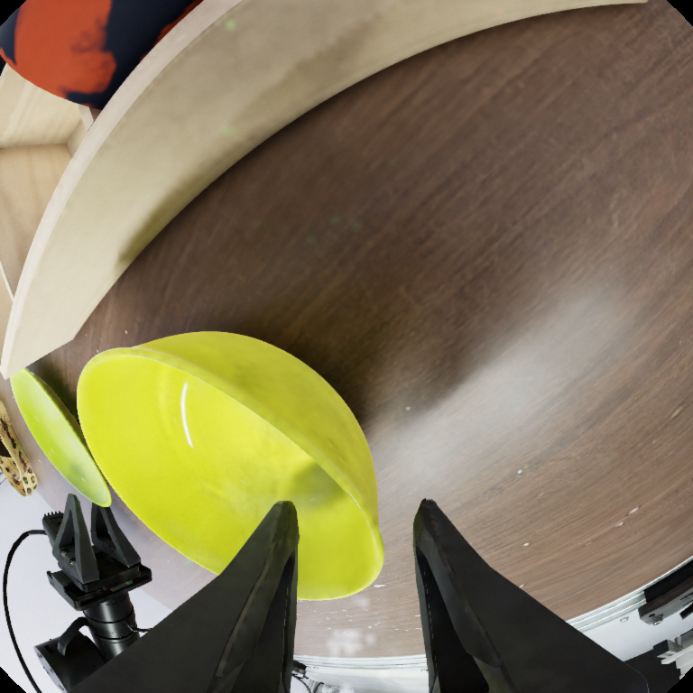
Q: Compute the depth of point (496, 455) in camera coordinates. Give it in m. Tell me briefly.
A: It's about 0.109 meters away.
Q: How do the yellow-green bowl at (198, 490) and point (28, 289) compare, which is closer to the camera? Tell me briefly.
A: The closer one is point (28, 289).
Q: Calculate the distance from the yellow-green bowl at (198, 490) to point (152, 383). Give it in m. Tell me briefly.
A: Looks like 0.056 meters.
